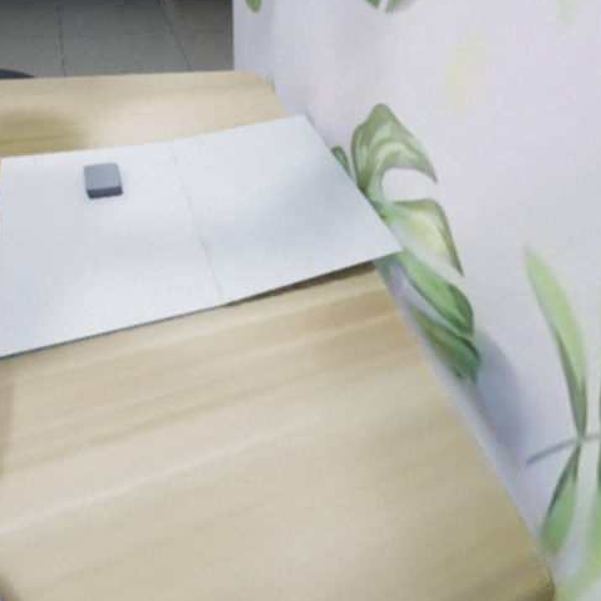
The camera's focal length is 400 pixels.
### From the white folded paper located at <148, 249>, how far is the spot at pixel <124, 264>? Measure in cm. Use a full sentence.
The actual distance between the white folded paper located at <148, 249> and the spot at pixel <124, 264> is close to 2 cm.

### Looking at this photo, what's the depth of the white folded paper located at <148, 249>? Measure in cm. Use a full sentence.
Looking through the camera, the white folded paper located at <148, 249> is about 31 cm away.

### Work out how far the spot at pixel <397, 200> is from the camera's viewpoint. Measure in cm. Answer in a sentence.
The distance from the camera to the spot at pixel <397, 200> comes out to 36 cm.

